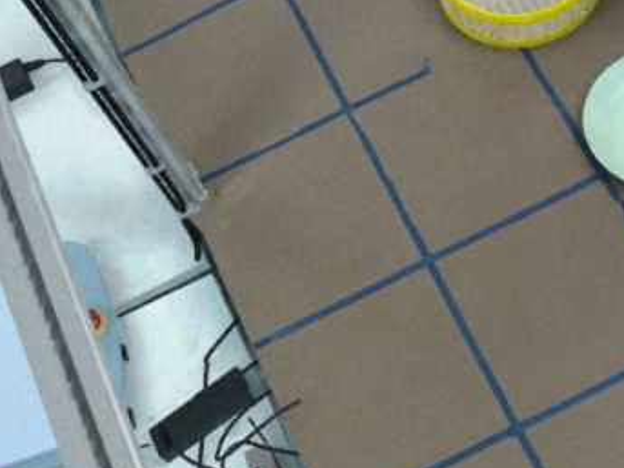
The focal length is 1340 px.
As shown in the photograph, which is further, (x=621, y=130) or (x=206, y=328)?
(x=206, y=328)

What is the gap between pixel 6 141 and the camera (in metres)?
0.699

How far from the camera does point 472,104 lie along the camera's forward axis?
1.727 m

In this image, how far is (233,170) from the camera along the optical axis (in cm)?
176.5

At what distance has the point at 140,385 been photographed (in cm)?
175.8

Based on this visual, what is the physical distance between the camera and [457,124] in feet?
5.642

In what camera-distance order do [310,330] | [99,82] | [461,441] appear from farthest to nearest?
[310,330] > [461,441] > [99,82]

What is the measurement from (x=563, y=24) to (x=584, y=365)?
17.87 inches

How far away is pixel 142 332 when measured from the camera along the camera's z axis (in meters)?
1.789

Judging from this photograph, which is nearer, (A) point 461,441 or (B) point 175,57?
(A) point 461,441

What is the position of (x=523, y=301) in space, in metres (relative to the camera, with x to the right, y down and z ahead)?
(0.253, 0.081, 1.601)

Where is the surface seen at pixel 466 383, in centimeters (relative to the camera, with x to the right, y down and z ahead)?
(18.2, 17.6, 157.5)

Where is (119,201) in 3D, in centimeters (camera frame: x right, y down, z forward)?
(-26.7, -4.5, 188.1)

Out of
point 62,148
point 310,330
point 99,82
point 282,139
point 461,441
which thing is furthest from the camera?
point 62,148

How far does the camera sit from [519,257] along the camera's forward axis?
1626 mm

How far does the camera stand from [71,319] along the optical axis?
648 millimetres

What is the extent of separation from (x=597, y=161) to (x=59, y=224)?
746mm

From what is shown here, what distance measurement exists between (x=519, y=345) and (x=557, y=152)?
0.259 m

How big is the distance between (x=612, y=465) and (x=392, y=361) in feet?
0.942

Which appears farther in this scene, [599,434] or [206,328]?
[206,328]

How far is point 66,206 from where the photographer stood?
1.896 meters

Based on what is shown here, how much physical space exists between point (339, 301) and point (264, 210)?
0.543 ft

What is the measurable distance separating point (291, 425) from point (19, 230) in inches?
37.47
